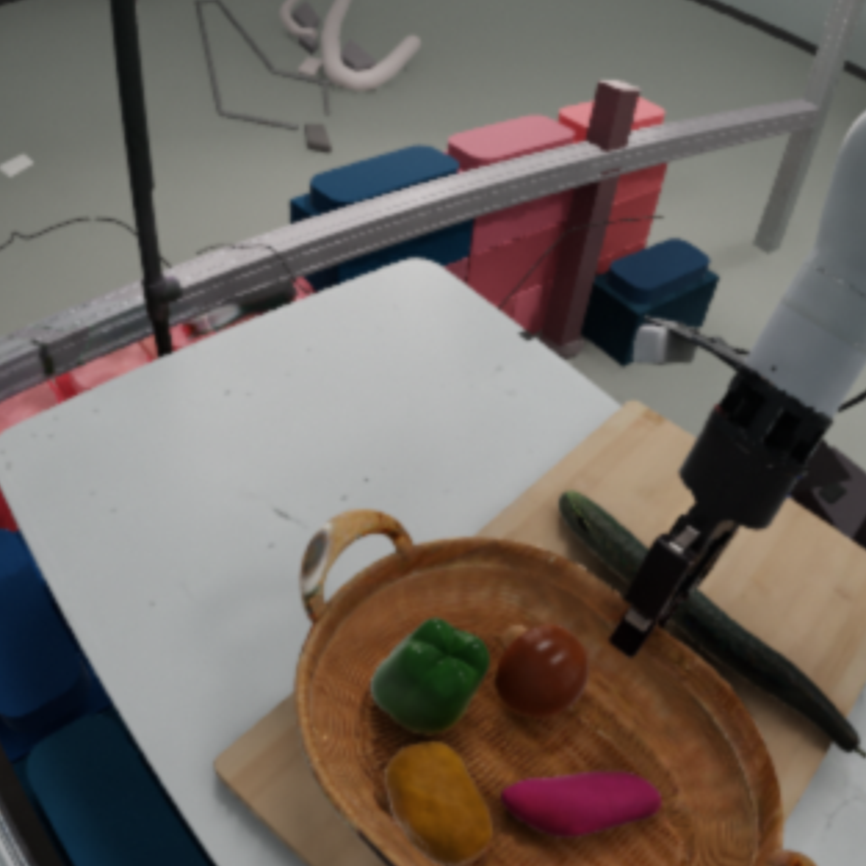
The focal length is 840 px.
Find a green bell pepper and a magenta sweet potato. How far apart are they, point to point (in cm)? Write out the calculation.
Green bell pepper: at (419, 673), depth ≈ 54.9 cm
Magenta sweet potato: at (582, 806), depth ≈ 54.1 cm
Difference across the image ≈ 14.3 cm
Depth difference = 54.9 - 54.1 = 0.8 cm
Total distance = √(difference across the image² + depth difference²) = √(14.3² + 0.8²) = 14.3 cm
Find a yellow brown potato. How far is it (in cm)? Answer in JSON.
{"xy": [457, 817], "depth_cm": 51.3}
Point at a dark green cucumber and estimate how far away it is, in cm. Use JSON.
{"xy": [726, 648], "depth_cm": 66.0}
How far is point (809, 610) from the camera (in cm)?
72.6
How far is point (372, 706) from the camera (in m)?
0.610
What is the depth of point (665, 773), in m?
0.603
